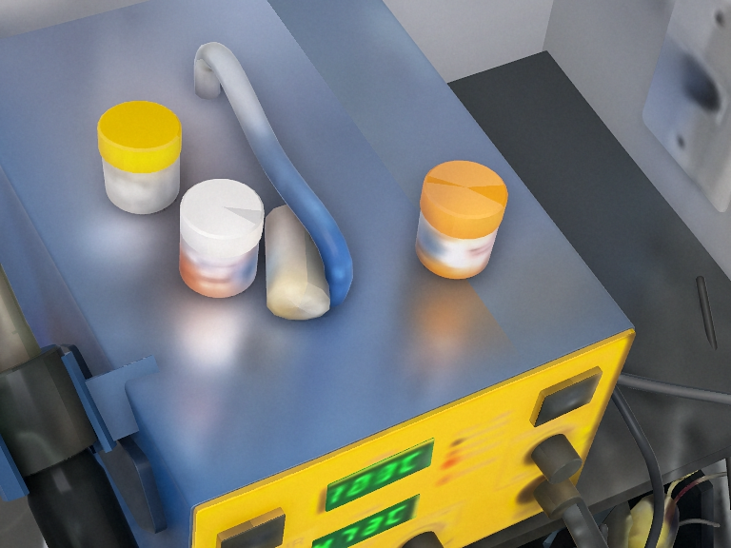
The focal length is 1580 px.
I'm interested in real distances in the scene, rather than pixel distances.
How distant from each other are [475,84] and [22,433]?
41.0 cm

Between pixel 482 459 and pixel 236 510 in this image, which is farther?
pixel 482 459

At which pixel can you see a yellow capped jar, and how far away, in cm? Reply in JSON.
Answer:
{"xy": [130, 185], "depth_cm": 61.0}

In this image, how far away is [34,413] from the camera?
1.811 ft

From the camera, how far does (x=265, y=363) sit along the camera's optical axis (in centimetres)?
58.7

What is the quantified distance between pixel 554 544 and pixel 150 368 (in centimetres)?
31.0

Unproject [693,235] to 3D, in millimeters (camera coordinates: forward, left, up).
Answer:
(830, -173, 20)

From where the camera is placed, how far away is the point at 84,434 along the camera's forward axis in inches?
22.12

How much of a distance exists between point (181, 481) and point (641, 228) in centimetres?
36.1

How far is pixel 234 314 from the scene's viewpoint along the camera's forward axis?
0.600 m

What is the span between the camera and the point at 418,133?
0.669 meters

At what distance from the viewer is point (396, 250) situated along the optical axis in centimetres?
62.8

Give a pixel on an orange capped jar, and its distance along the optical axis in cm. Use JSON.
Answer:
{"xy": [460, 257], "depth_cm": 60.9}

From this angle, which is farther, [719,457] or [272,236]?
[719,457]

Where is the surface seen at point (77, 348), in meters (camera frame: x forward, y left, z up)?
(0.624, 0.114, -0.030)

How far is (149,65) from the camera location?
0.678 meters

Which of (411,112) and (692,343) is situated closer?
(411,112)

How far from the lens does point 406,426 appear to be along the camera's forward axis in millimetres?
577

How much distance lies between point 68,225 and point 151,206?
0.033 metres

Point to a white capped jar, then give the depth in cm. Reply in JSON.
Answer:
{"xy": [232, 277], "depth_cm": 59.4}
